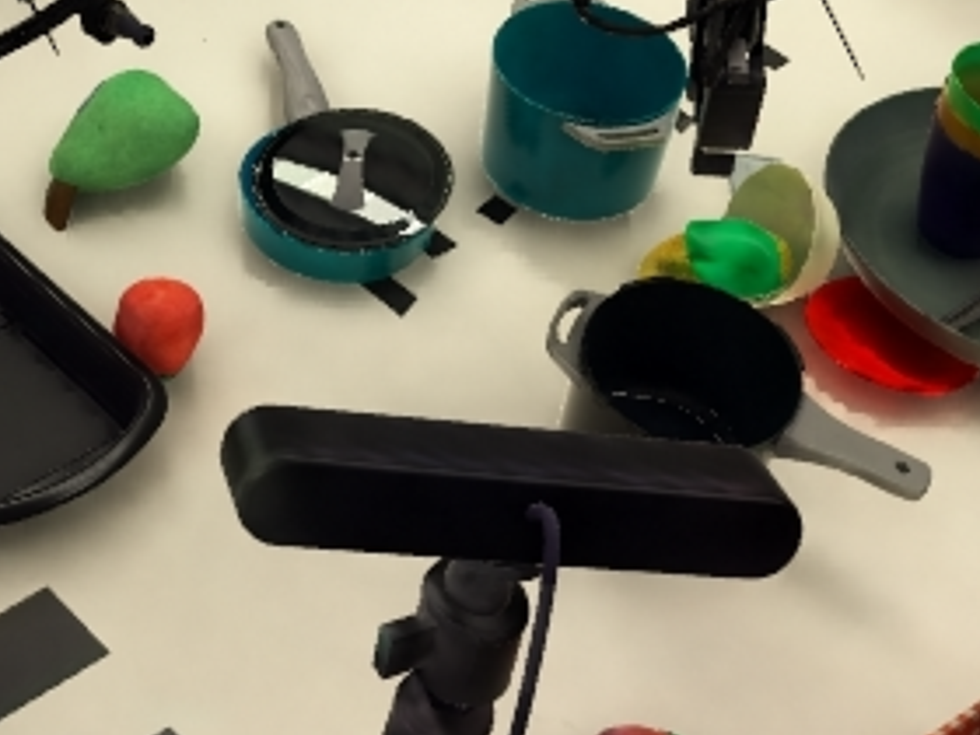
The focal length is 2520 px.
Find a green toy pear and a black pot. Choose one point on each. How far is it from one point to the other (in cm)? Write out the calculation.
Green toy pear: pixel (159, 138), depth ~ 139.1 cm
Black pot: pixel (712, 341), depth ~ 131.1 cm
Difference in the image plane ~ 31.7 cm
Depth difference = 139.1 - 131.1 = 8.0 cm
Straight-line distance = sqrt(difference in the image plane**2 + depth difference**2) = sqrt(31.7**2 + 8.0**2) = 32.7 cm
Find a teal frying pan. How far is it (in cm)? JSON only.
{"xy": [278, 243], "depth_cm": 137.4}
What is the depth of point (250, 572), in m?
1.221
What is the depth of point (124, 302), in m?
1.282
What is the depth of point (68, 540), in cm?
122.0
